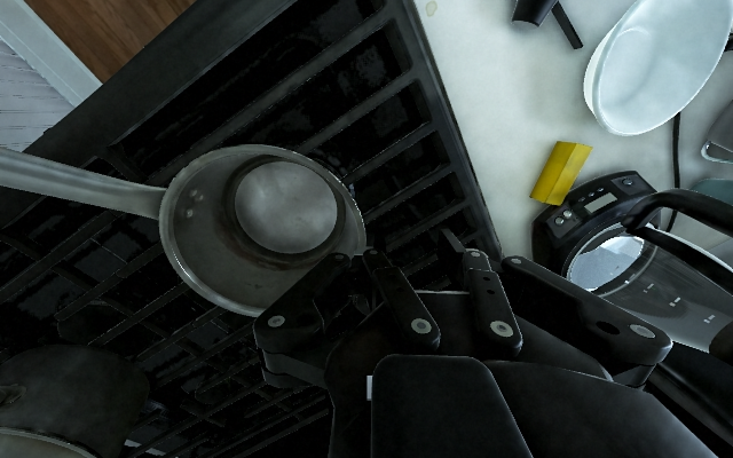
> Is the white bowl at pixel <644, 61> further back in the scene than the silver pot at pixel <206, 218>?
Yes
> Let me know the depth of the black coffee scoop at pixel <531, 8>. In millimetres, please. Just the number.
215
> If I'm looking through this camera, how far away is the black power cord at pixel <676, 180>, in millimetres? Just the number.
353
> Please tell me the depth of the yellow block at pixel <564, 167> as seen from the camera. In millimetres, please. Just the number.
291
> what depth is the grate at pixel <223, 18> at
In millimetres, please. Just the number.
184
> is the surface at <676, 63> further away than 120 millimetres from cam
Yes
